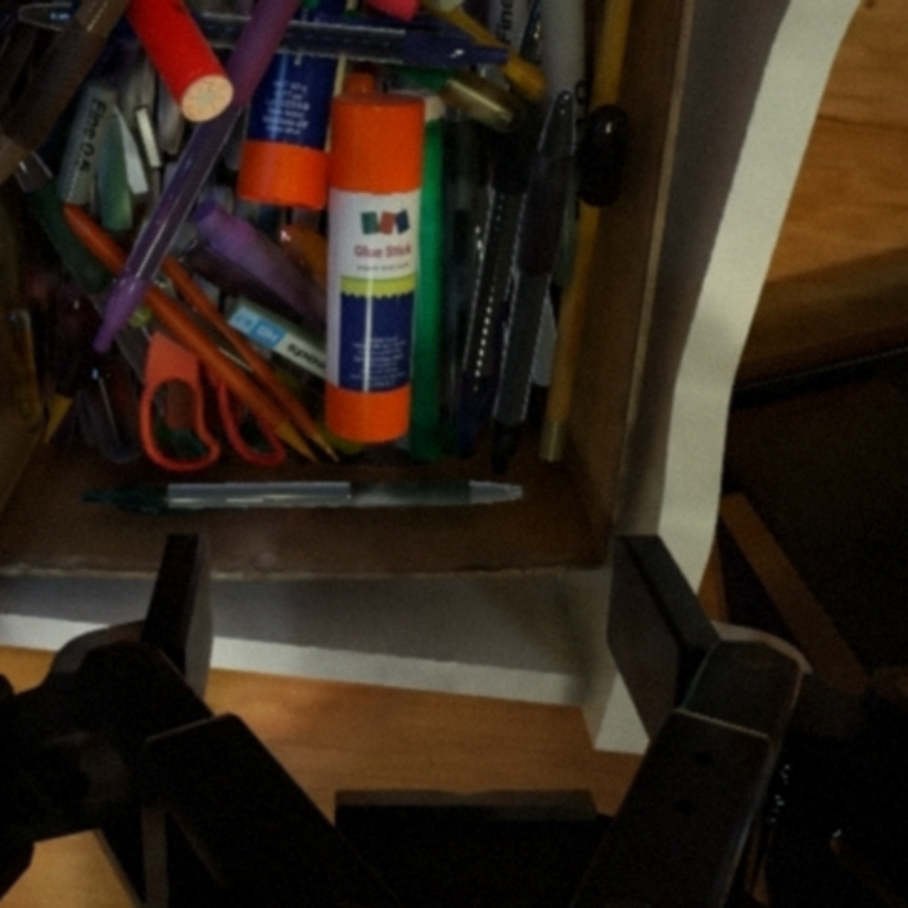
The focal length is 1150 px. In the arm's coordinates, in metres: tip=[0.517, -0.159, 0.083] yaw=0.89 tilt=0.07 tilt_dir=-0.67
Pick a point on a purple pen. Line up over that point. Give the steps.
Purple pen: at (258, 38)
Where the gripper would land: (373, 284)
Gap right in the image ≈ -0.033 m
Gap up in the image ≈ 0.069 m
Image right, in the arm's axes = (cos(yaw), sin(yaw)) = (cos(0.89), sin(0.89)) = (0.629, 0.777)
Image up, in the arm's axes = (-sin(yaw), cos(yaw)) = (-0.777, 0.629)
Move = gap right * image right + gap up * image up = -0.033 * (0.629, 0.777) + 0.069 * (-0.777, 0.629) = (-0.074, 0.018) m
New position = tip + move = (0.517, -0.159) + (-0.074, 0.018) = (0.443, -0.141) m
Distance to move = sqrt((-0.074)^2 + 0.018^2) = 0.076 m
Lined up before moving (within 0.02 m)? 0.076 >= 0.02, so no
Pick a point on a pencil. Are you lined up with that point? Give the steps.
Pencil: at (589, 220)
Where the gripper would land: (373, 284)
Gap right in the image ≈ 0.065 m
Gap up in the image ≈ 0.017 m
Image right, in the arm's axes = (cos(yaw), sin(yaw)) = (cos(0.89), sin(0.89)) = (0.629, 0.777)
Image up, in the arm's axes = (-sin(yaw), cos(yaw)) = (-0.777, 0.629)
Move = gap right * image right + gap up * image up = 0.065 * (0.629, 0.777) + 0.017 * (-0.777, 0.629) = (0.028, 0.061) m
New position = tip + move = (0.517, -0.159) + (0.028, 0.061) = (0.545, -0.098) m
Distance to move = sqrt(0.028^2 + 0.061^2) = 0.067 m
Lined up (within 0.02 m)? 0.067 >= 0.02, so no
